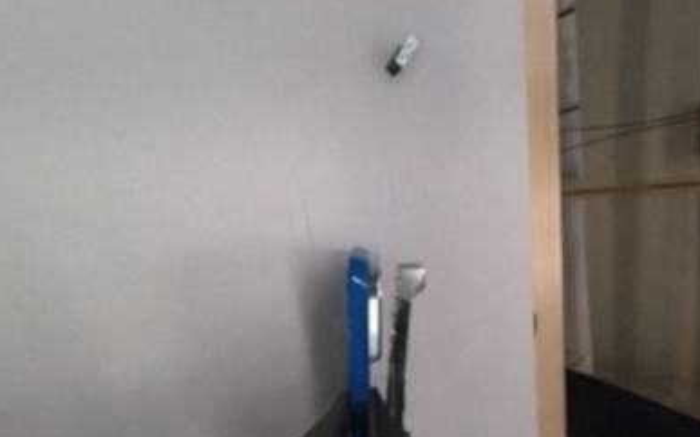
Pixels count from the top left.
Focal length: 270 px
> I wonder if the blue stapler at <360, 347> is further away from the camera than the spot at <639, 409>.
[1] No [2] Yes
1
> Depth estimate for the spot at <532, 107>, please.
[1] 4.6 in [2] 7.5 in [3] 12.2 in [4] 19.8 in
3
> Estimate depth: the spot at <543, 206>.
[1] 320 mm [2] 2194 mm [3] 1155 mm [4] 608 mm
1
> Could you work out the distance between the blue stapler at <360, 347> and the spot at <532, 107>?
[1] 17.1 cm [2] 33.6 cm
2
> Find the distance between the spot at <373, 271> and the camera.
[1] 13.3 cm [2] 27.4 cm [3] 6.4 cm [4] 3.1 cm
1
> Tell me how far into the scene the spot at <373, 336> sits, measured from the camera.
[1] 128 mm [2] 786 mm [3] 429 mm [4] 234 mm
1
